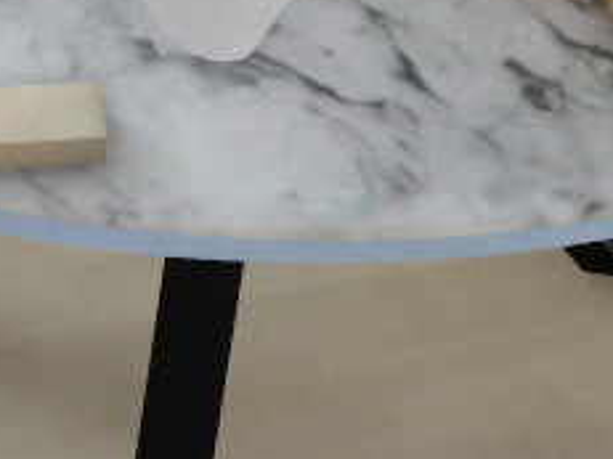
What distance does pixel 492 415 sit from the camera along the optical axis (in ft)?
4.985

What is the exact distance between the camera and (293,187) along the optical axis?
0.675 metres

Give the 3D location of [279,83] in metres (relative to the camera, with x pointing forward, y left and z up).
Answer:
(0.702, 0.009, 0.052)

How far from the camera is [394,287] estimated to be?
1.576 meters

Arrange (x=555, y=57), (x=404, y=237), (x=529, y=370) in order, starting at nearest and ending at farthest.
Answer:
(x=404, y=237) → (x=555, y=57) → (x=529, y=370)

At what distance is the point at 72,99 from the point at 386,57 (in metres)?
0.122

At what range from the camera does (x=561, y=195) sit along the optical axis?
690 mm

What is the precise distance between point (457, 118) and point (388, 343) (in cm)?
85.0

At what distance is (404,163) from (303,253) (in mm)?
49

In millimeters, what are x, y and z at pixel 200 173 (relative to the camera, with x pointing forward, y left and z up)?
(673, 36, 19)

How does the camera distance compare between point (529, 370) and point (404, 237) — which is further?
point (529, 370)

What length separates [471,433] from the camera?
150.7 centimetres

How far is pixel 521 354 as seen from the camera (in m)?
1.557

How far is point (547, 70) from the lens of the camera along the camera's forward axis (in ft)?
2.376

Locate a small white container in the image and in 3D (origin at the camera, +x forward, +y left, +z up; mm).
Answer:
[216, 11], at (681, 31, 76)

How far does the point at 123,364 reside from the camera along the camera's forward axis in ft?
4.912

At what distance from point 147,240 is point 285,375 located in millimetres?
856
